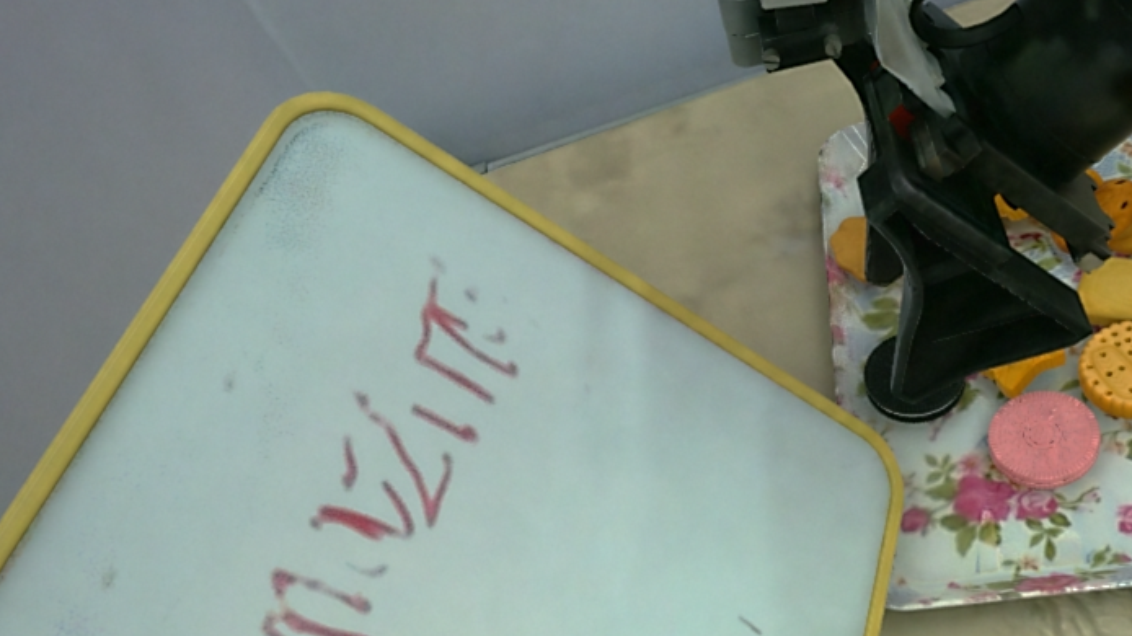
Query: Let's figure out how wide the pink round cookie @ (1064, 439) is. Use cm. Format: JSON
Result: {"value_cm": 4.5}
